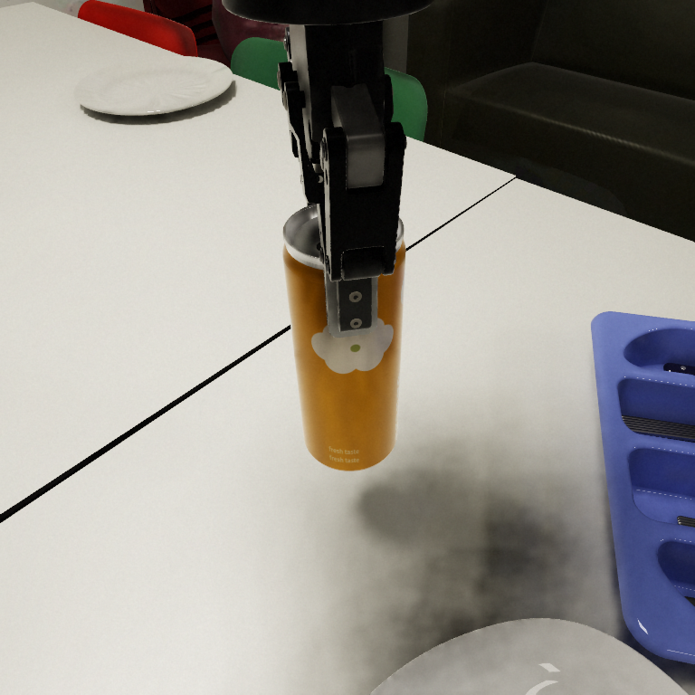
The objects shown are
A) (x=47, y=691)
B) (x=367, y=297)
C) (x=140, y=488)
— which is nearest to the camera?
(x=367, y=297)

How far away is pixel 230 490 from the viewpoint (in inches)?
16.95

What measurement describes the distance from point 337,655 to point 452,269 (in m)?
0.402

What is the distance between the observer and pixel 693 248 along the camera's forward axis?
642mm

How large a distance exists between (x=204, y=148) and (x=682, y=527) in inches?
29.84

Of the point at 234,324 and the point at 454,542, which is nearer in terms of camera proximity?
the point at 454,542

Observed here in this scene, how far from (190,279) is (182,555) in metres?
0.315

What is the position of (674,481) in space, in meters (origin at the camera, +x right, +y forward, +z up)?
(0.229, 0.410, -0.094)

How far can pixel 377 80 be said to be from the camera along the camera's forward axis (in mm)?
193

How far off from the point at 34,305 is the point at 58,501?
0.250 meters

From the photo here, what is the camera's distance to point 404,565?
386 mm

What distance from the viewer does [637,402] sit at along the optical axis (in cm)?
45.7

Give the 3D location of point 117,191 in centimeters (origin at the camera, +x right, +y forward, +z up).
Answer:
(-30.0, 76.3, 20.4)

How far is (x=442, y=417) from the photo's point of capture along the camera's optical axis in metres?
0.476

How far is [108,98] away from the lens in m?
0.979

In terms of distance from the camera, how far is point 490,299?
0.585 metres

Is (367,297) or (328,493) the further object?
(328,493)

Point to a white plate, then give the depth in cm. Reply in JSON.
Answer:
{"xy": [109, 85], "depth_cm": 101.7}
